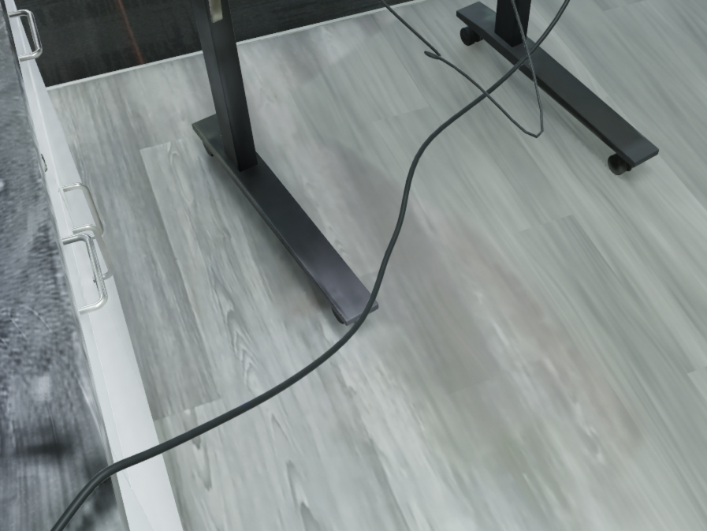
What distance is the spot at x=540, y=431 from the camera at? Answer in a sentence.
Answer:
The distance from the camera to the spot at x=540, y=431 is 165 cm.
Could you estimate how far the spot at x=623, y=336 is from the camera? Answer in a sentence.
Answer:
Relative to the camera, the spot at x=623, y=336 sits at a depth of 178 cm.
How far does the spot at x=396, y=528 lie from the point of view of this shot? Answer in a sentence.
Answer:
The spot at x=396, y=528 has a depth from the camera of 154 cm.
is the camera less than 100 cm away from the spot at x=645, y=231
Answer yes or no.
Answer:
No
